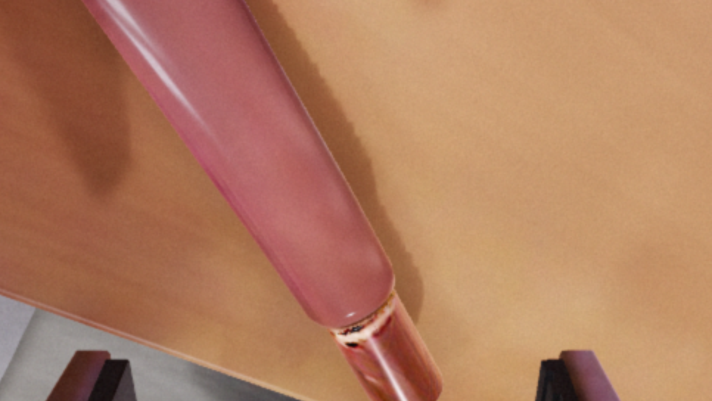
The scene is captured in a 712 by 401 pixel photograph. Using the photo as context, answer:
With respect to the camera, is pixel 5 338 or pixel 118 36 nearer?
pixel 118 36

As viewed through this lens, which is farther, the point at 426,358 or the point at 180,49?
the point at 426,358

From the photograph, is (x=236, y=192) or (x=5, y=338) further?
(x=5, y=338)

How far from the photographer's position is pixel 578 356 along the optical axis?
102 millimetres

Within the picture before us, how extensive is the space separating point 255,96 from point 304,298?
0.124 feet

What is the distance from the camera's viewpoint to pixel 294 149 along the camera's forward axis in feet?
0.43

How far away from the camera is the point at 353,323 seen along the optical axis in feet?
0.47

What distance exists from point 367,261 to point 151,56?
52 mm

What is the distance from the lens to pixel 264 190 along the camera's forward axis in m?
0.13

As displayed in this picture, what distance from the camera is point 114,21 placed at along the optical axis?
125 mm

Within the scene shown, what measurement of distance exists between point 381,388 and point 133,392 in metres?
0.06

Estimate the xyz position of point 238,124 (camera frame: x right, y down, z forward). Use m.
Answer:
(-0.020, -0.013, 0.129)

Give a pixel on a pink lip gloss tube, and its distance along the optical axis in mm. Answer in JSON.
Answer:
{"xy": [182, 62], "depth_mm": 126}

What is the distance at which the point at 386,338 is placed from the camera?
14.3 centimetres

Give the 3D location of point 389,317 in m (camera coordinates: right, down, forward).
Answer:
(0.006, 0.022, 0.143)

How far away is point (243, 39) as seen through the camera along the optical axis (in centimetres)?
12.9

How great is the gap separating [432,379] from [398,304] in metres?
0.02

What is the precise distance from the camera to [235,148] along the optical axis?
12.9cm
